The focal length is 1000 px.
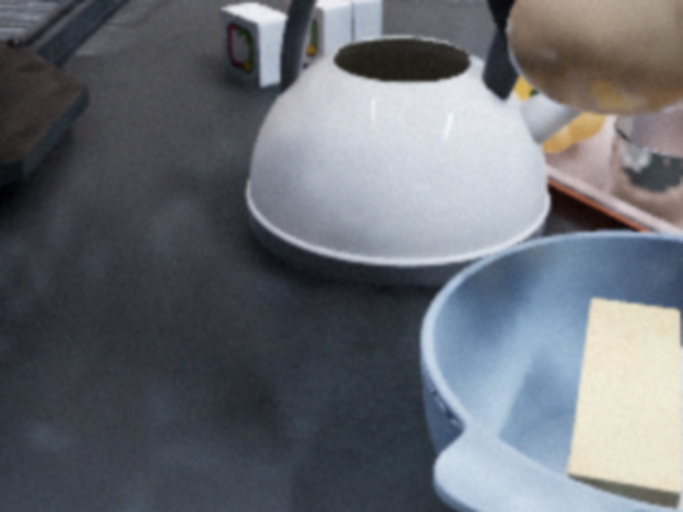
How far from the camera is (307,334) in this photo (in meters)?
0.345

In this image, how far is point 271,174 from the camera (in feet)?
1.244

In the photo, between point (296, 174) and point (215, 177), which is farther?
point (215, 177)

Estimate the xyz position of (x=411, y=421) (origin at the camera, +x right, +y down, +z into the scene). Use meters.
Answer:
(0.021, 0.050, 0.305)

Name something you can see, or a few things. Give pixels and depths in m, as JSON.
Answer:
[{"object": "white kettle", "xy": [403, 179], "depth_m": 0.354}, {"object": "light brown egg", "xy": [602, 6], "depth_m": 0.218}]

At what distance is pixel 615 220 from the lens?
41.9 cm

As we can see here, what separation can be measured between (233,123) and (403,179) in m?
0.177

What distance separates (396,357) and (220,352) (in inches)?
2.31

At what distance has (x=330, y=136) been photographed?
36.2 cm

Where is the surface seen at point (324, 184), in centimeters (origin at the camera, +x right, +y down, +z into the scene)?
(-0.6, -2.6, 36.1)

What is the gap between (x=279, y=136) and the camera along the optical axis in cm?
37.9

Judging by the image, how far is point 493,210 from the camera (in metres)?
0.364

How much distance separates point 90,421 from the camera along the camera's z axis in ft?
1.000

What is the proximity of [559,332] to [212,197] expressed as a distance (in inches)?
7.31

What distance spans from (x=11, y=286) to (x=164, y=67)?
24.1 centimetres

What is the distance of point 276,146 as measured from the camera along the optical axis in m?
0.379
